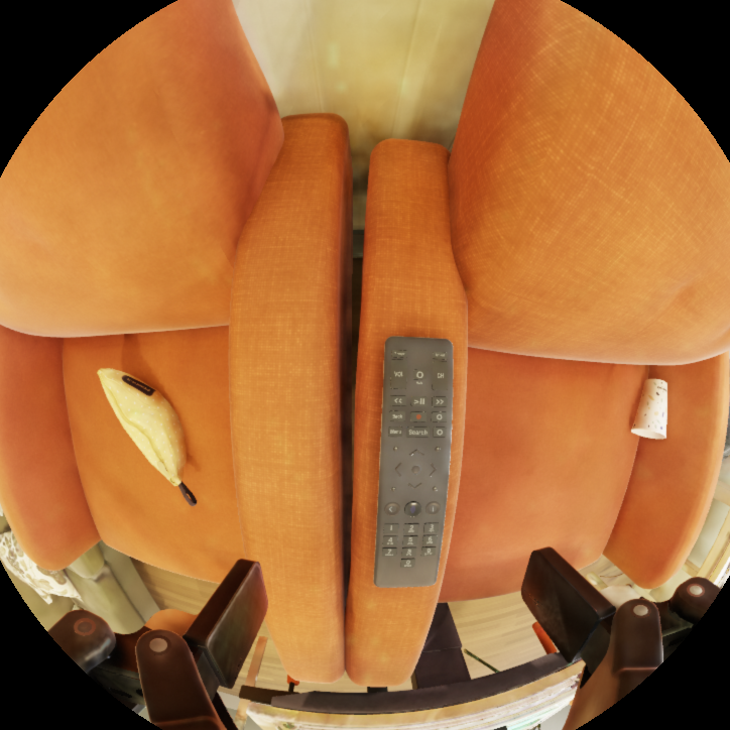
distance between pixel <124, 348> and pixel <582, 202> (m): 0.590
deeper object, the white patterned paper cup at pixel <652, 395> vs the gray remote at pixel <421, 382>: white patterned paper cup
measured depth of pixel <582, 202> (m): 0.100
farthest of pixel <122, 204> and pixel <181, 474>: pixel <181, 474>
